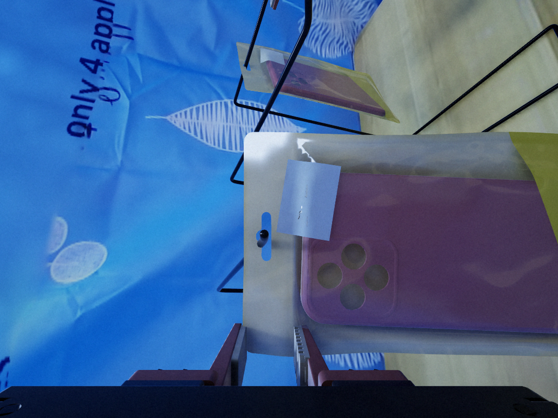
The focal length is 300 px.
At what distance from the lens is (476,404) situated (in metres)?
0.073

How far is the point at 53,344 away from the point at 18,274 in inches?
4.37

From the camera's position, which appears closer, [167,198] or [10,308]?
[10,308]

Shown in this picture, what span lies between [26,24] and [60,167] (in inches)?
10.27

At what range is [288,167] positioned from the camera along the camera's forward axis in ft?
0.531

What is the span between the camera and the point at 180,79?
0.545m

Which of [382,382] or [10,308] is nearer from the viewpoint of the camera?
[382,382]

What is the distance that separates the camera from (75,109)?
0.466 metres

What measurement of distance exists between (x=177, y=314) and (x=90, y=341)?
9.8cm

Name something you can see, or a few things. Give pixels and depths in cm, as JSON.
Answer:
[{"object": "phone case packet", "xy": [309, 73], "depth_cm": 37.9}]

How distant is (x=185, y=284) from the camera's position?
1.326ft

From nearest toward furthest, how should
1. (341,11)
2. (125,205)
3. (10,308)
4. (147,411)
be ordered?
(147,411)
(10,308)
(125,205)
(341,11)

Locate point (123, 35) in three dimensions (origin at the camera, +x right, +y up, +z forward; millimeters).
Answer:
(-278, 310, 532)

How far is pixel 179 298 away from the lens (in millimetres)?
395

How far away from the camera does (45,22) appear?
0.492m

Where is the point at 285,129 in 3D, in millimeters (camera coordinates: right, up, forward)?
(11, 151, 570)

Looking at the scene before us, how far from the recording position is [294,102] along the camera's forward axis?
59.6 centimetres

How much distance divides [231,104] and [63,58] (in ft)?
0.913
